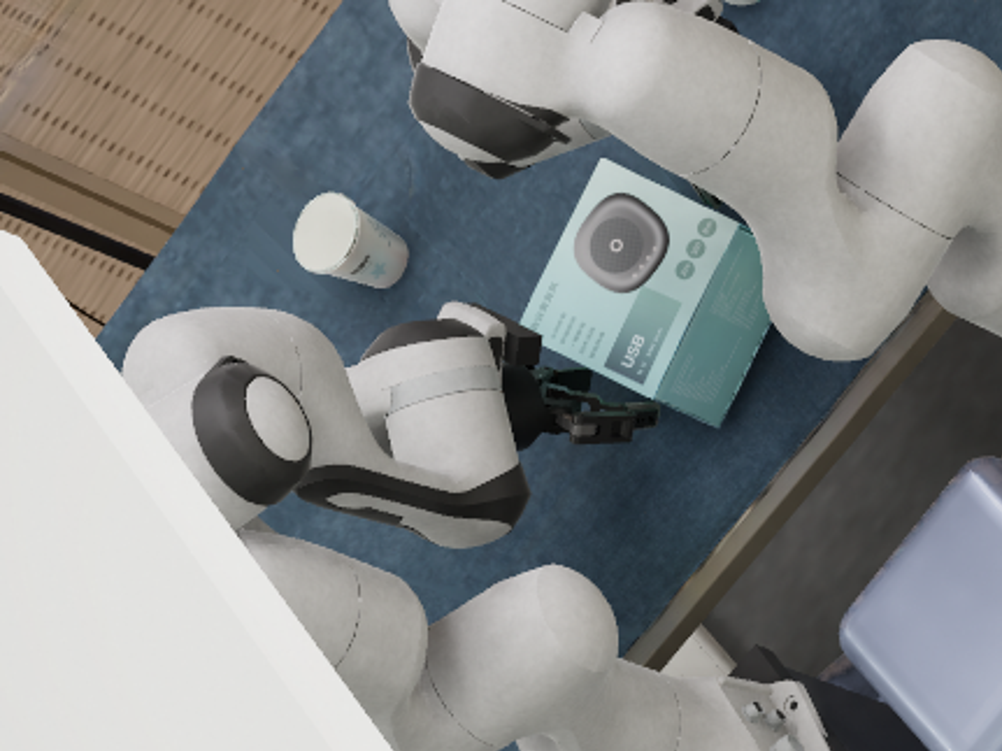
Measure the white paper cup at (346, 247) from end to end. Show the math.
Real span ≈ 10.5 cm
Edge pixels: (300, 214), (394, 283)
Apparent span = √((394 − 300)² + (283 − 214)²) = 117 px
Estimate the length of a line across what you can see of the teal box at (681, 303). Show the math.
Real span ≈ 19.7 cm
Edge pixels: (558, 242), (761, 344)
Apparent span = √((761 − 558)² + (344 − 242)²) = 227 px
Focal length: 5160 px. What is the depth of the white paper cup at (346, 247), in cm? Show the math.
Depth = focal length × real span ÷ apparent span = 5160 × 10.5 ÷ 117 = 463.1 cm
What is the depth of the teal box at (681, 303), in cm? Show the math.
Depth = focal length × real span ÷ apparent span = 5160 × 19.7 ÷ 227 = 447.8 cm
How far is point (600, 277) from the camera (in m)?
4.33
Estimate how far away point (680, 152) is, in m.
3.67
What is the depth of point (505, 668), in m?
3.90
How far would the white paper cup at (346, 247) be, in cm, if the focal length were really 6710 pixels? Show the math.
Depth = focal length × real span ÷ apparent span = 6710 × 10.5 ÷ 117 = 602.2 cm
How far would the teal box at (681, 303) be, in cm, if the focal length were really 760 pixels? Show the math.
Depth = focal length × real span ÷ apparent span = 760 × 19.7 ÷ 227 = 66.0 cm
